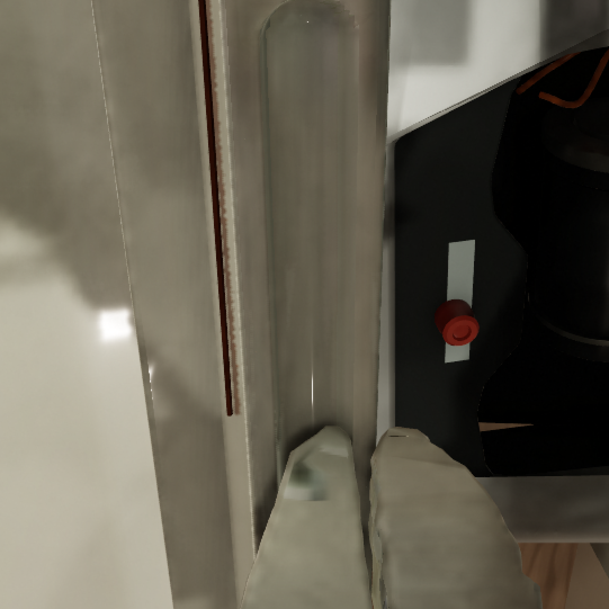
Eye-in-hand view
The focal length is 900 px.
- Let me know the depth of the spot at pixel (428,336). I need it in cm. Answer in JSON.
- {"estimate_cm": 56.7}
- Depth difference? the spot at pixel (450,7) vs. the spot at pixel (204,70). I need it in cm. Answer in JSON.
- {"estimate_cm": 33.9}
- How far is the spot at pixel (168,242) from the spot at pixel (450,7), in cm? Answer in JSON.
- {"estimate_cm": 33.1}
